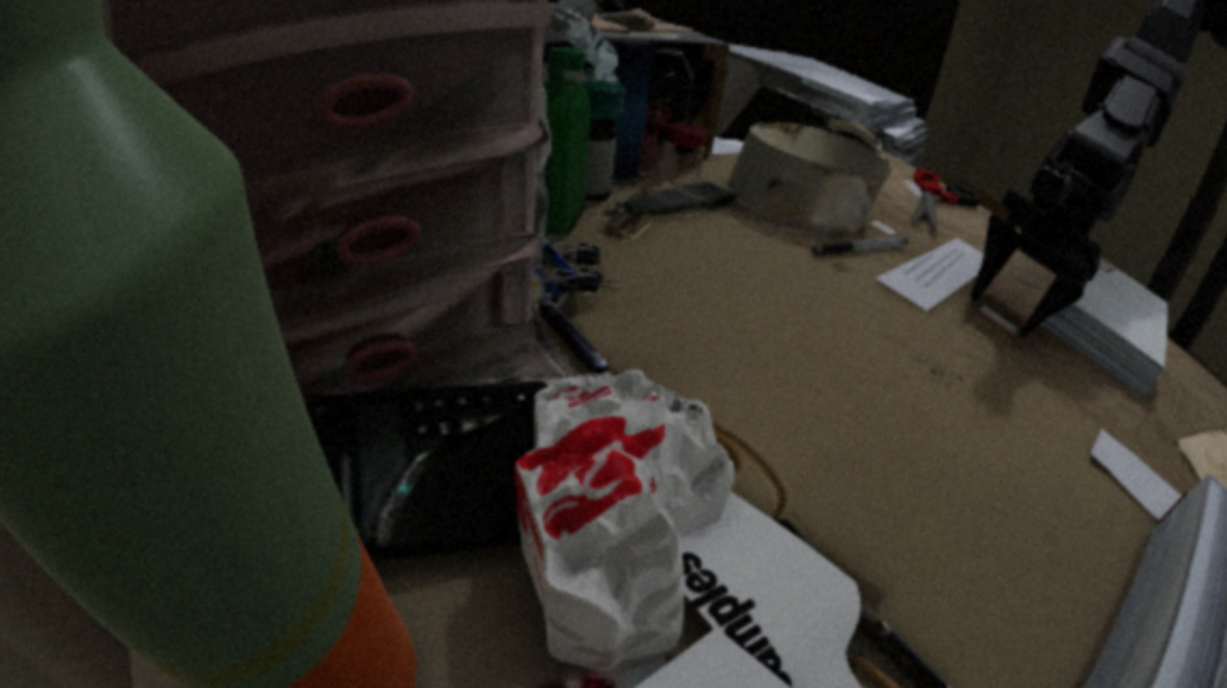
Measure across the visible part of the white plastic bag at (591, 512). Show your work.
Physical span ≈ 6.1 cm
Endpoints: (517, 492), (682, 538)
Span in pixels = √((682 − 517)² + (538 − 492)²) = 171 px
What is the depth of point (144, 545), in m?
0.066
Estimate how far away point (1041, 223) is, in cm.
41.9
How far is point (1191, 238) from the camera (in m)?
0.740
